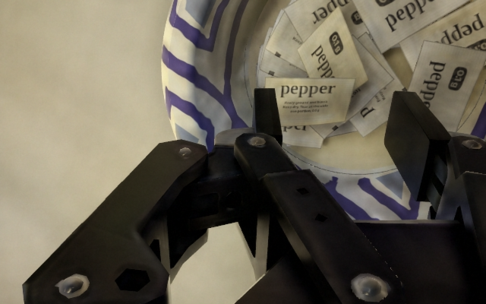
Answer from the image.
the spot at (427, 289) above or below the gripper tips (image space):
Below
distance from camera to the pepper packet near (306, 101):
190 millimetres
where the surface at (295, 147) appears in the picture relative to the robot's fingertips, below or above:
Below
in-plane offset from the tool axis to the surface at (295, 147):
Left by 7 millimetres, then down by 30 millimetres
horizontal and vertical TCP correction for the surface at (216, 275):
Left by 45 millimetres, then down by 104 millimetres
